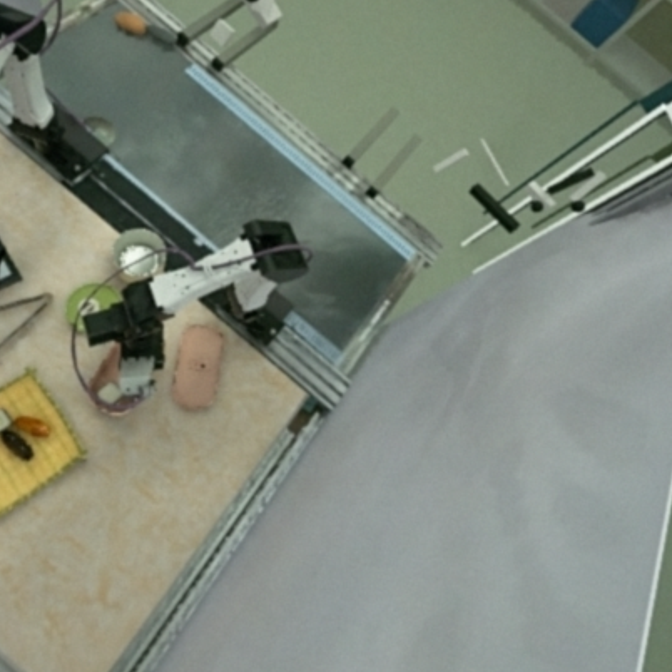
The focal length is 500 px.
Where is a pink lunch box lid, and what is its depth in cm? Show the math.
Location: (186, 393)
Endpoints: (190, 409), (205, 324)
Size in the image = √((205 − 190)² + (409 − 324)²) = 86 px
Physical size ≈ 19.2 cm
Distance from the camera = focal length × physical size / size in the image = 500 × 19.2 / 86 = 111.6 cm
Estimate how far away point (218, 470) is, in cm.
107.2
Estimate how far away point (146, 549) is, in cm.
98.3
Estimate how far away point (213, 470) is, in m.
1.070
